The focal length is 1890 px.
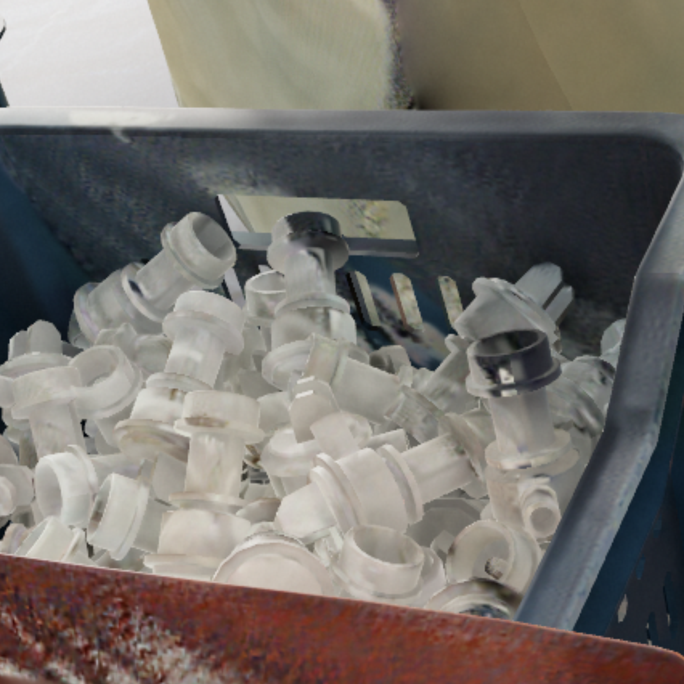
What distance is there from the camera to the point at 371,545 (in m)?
0.61

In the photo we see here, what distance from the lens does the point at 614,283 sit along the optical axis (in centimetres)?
67.9

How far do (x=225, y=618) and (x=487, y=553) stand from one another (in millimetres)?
141

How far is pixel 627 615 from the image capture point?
1.960 ft

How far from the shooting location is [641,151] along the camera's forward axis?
0.64 meters

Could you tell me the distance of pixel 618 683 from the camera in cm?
43.3

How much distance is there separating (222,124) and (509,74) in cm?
13.5

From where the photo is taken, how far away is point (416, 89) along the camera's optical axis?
2.464ft

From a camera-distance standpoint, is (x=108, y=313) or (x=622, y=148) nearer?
(x=622, y=148)

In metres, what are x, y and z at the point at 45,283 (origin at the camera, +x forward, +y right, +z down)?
(0.806, -0.127, -0.025)

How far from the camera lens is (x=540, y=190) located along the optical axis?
26.25 inches

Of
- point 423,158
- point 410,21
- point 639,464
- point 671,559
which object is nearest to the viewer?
point 639,464

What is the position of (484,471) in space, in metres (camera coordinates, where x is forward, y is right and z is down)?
(0.624, 0.047, 0.043)

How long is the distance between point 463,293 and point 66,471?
6.41 inches

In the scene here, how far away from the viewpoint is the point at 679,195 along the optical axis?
60.4 cm

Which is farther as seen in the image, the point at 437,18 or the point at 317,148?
the point at 437,18

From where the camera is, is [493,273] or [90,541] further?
[493,273]

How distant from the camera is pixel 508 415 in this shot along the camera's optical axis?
595mm

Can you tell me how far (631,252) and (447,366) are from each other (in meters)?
0.08

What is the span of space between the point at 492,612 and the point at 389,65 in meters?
0.26

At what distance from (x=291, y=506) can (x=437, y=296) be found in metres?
0.14

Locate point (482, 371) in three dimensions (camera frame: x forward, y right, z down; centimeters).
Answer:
(59.0, 4.4, 0.9)

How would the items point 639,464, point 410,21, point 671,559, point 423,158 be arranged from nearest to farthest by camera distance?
point 639,464 → point 671,559 → point 423,158 → point 410,21
